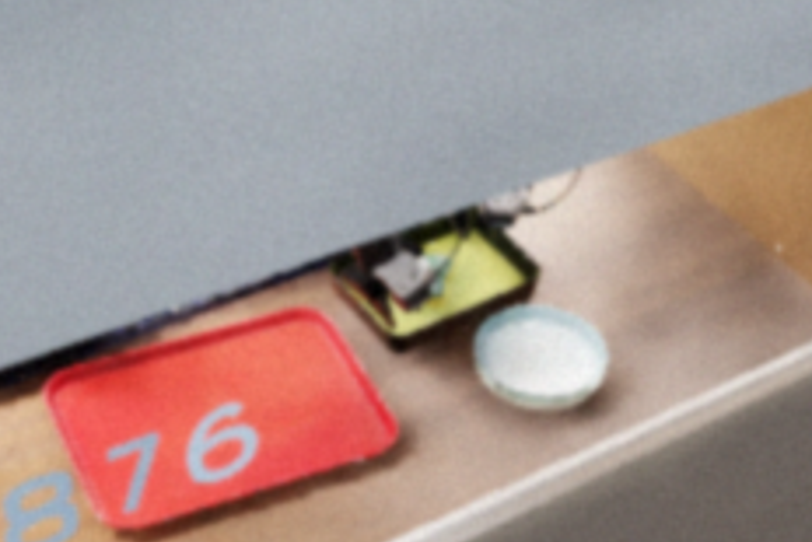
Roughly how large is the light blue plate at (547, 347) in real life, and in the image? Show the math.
True size: about 17.8 cm
Edges: (476, 351), (604, 351)
Size in the image = 604 - 476 = 128 px
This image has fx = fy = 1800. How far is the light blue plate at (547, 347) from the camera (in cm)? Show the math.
Distance from the camera = focal length * true size / size in the image = 1800 * 17.8 / 128 = 250.3 cm
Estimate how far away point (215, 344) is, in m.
2.473
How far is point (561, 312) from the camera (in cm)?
254.0
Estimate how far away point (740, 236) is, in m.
2.761
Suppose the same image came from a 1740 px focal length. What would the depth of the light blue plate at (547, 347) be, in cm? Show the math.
Distance from the camera = focal length * true size / size in the image = 1740 * 17.8 / 128 = 242.0 cm
